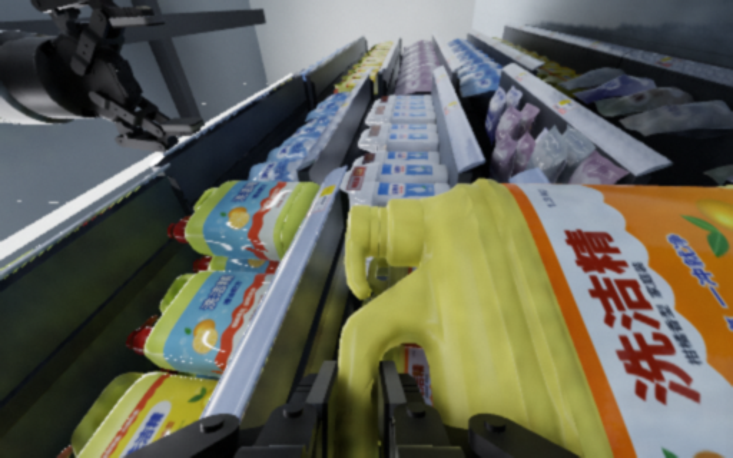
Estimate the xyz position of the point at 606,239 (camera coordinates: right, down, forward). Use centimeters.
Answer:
(9.1, 0.4, 11.1)

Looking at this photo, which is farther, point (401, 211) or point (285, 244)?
point (285, 244)

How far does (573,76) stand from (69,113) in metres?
1.574

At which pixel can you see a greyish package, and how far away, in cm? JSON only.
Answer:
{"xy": [687, 119], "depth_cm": 67.9}

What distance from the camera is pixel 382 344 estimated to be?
0.368 ft

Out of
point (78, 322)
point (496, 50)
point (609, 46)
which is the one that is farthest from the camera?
point (496, 50)

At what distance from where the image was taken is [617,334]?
0.090m

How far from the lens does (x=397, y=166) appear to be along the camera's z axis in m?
0.619

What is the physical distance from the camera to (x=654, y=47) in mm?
1114

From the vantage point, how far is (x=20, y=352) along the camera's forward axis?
336 mm

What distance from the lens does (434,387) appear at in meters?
0.116

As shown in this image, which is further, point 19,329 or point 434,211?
point 19,329

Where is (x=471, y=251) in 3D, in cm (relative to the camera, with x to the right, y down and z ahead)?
(4.1, 0.9, 11.4)

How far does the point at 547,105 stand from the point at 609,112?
279 mm

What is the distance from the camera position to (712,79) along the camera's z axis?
2.419ft

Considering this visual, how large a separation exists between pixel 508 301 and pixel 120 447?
40.0 cm

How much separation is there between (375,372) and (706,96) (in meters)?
1.153

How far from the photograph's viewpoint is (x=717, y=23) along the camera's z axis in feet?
2.911
